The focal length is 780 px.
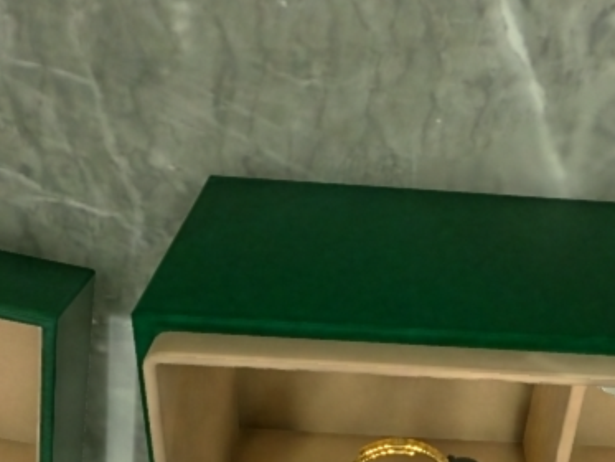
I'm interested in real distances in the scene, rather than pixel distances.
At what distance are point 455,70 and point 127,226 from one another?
0.090 metres

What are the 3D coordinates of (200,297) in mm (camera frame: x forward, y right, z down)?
(145, -19, 12)

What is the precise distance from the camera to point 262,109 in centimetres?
18.2

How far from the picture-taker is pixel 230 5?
172 millimetres

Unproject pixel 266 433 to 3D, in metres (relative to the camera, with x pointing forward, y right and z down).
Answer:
(0.220, -0.011, 0.056)

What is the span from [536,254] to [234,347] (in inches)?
2.56

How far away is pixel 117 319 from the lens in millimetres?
216

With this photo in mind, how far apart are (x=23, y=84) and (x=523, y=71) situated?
0.113 metres

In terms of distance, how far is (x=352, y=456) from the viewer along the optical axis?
21.1cm

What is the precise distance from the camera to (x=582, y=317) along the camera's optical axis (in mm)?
138

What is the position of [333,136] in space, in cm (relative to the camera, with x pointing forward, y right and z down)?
(18.3, 0.6, -2.2)

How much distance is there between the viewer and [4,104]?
0.623 ft

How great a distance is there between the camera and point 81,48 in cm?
18.1

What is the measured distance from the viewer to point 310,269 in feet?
0.502

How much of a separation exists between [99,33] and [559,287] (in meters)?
0.113

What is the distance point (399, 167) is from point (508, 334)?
6.2cm

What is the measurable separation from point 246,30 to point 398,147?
43 mm

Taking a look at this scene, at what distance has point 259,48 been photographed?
0.175 meters
